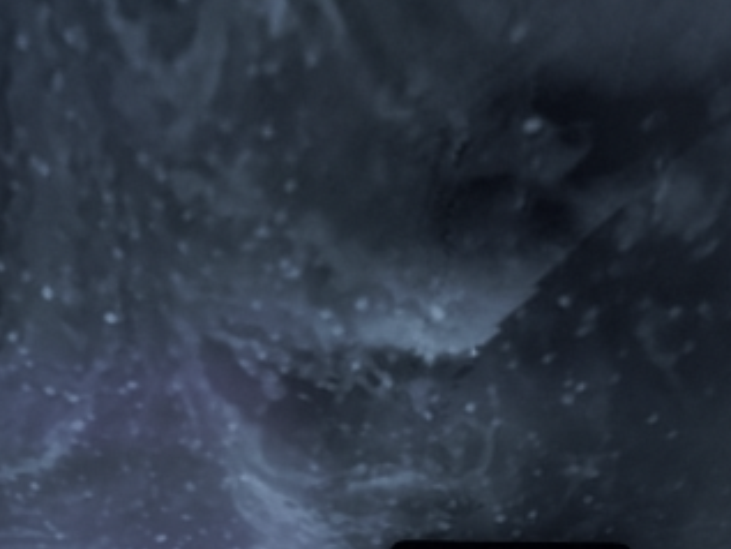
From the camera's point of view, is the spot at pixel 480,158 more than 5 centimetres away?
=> Yes.
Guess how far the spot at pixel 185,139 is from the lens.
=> 10.1 centimetres.
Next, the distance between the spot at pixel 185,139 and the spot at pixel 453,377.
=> 5.3 centimetres.
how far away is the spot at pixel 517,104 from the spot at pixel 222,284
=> 5.2 centimetres.
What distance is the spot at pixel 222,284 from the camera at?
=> 10.6 centimetres.
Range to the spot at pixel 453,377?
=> 10.3 centimetres.
